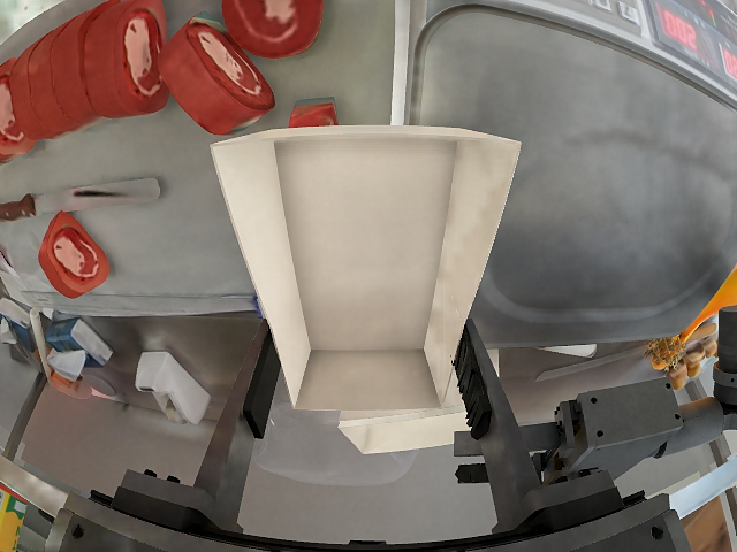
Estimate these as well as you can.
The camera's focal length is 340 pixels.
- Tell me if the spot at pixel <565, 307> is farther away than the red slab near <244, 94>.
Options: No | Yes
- Yes
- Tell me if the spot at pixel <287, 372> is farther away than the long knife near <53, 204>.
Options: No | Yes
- No
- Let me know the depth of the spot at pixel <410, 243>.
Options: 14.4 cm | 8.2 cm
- 14.4 cm
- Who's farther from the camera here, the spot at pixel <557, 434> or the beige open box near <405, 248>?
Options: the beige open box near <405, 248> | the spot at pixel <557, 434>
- the spot at pixel <557, 434>
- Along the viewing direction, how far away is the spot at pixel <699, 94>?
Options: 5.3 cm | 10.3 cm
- 10.3 cm
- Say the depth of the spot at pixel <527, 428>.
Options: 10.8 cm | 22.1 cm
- 22.1 cm
